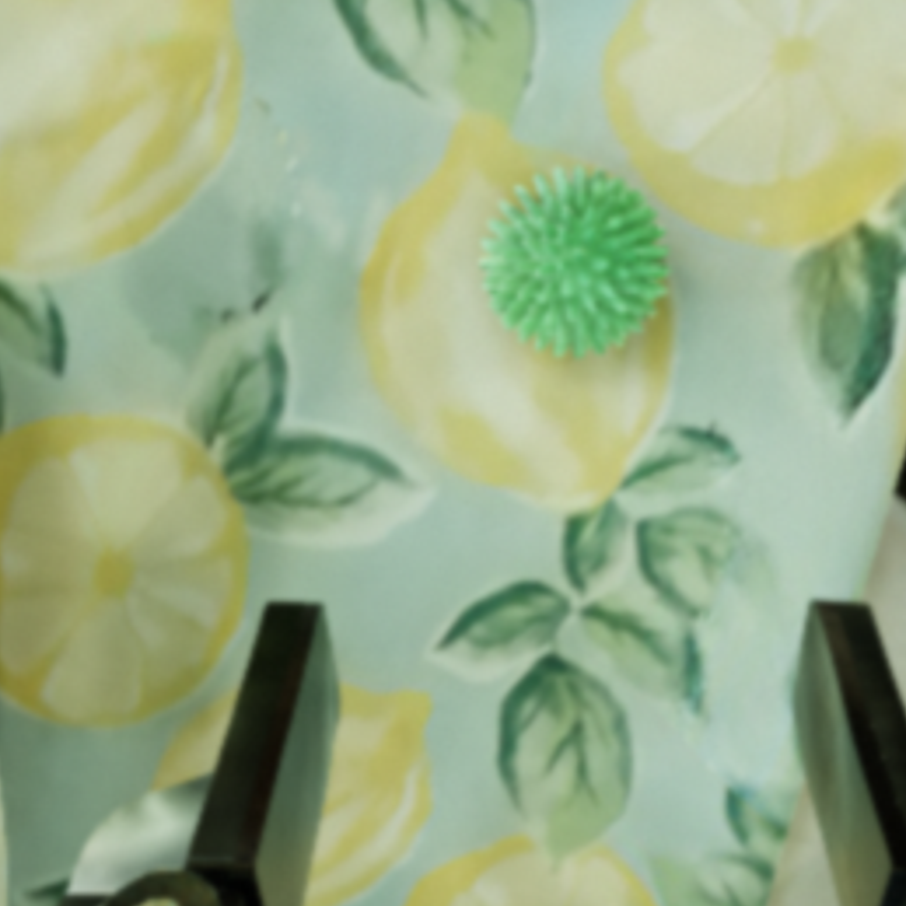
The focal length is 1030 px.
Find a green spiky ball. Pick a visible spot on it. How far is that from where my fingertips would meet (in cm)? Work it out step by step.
Where the fingertips would meet: pixel (570, 623), depth ≈ 14.1 cm
Green spiky ball: pixel (606, 236), depth ≈ 19.9 cm
Forward = object depth − fingertip depth = 19.9 − 14.1 = 5.8 cm
Right of the fingertips ≈ 0.8 cm
Down from the fingertips ≈ -6.2 cm
Total distance = √(forward² + right² + down²) = √(5.8² + 0.8² + (-6.2)²) = 8.5 cm
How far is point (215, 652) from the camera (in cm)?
24.9
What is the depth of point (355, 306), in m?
0.233
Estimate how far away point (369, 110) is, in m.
0.225
